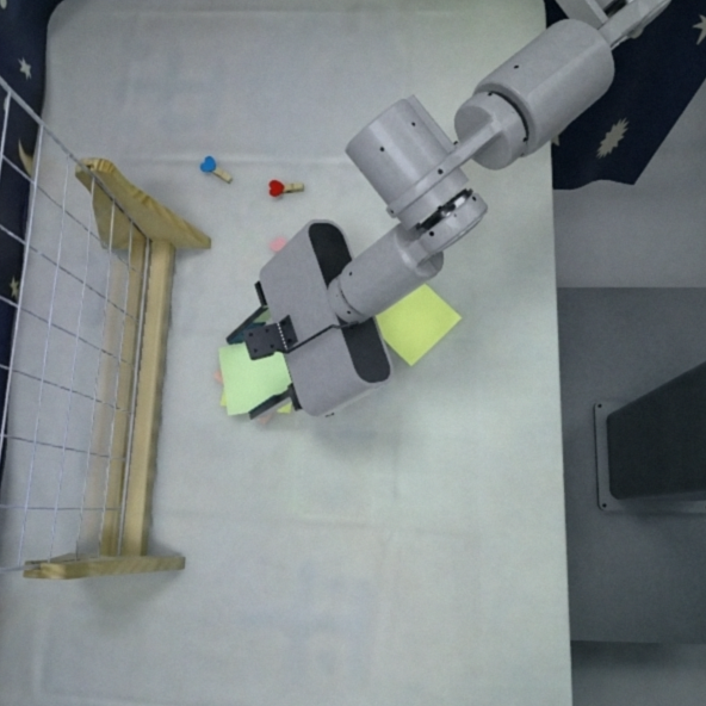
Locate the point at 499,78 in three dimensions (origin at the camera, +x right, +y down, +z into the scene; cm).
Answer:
(11.1, -21.0, 58.6)

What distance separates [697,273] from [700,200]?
0.161 m

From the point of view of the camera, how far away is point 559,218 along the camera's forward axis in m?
1.629

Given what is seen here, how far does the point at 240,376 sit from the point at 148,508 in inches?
6.64

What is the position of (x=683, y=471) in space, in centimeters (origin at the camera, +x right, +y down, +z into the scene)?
(38.0, 13.6, 88.2)

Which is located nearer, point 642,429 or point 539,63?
point 539,63

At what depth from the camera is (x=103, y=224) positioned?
82.0 cm

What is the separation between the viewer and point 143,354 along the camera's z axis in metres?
0.838

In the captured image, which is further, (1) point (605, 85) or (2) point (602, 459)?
(2) point (602, 459)

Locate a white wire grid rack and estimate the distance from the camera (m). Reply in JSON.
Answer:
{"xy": [163, 233], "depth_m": 0.840}

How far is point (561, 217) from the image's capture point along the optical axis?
5.347ft

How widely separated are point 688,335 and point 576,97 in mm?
796

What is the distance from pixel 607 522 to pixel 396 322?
0.602m

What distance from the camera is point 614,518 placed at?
1224mm

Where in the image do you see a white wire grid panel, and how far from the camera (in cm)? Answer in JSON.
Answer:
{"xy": [146, 270], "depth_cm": 85.0}

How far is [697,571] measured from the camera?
1197 millimetres

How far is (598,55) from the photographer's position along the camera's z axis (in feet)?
1.971

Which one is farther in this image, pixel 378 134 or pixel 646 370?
pixel 646 370

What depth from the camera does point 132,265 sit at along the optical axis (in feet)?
2.826
